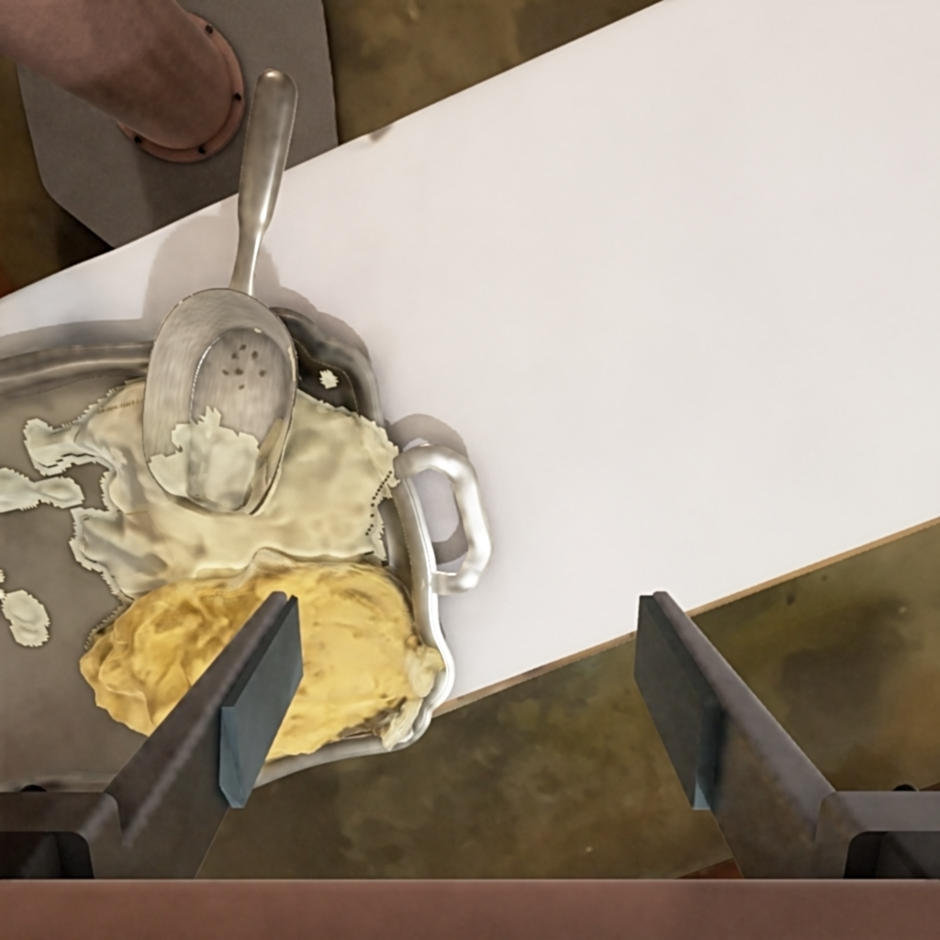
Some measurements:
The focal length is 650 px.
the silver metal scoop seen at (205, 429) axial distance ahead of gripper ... 28 centimetres.
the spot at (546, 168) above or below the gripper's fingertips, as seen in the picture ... Above.
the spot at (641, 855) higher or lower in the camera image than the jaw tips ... Lower.
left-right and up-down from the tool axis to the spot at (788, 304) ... Right: 22 centimetres / up: 8 centimetres.
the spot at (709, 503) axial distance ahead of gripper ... 32 centimetres.
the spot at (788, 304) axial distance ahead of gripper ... 32 centimetres.
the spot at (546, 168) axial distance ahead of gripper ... 32 centimetres.
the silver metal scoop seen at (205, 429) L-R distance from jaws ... Left: 17 centimetres.
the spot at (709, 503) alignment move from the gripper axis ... Right: 18 centimetres / down: 7 centimetres.
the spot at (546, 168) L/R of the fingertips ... Right.
